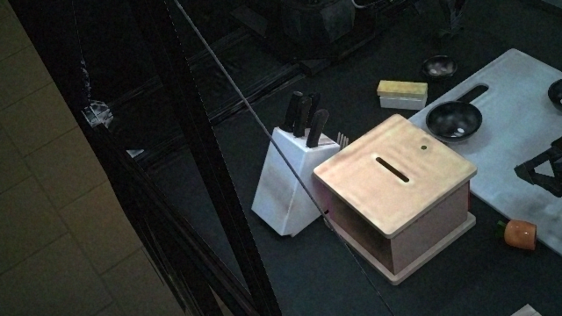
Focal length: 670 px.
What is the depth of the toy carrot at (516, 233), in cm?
82.1
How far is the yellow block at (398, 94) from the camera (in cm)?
105.9
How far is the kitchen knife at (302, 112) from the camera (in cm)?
91.5
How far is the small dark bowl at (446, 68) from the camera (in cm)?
107.9
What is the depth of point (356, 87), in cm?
114.4
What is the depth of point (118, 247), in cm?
202.2
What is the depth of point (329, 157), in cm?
90.7
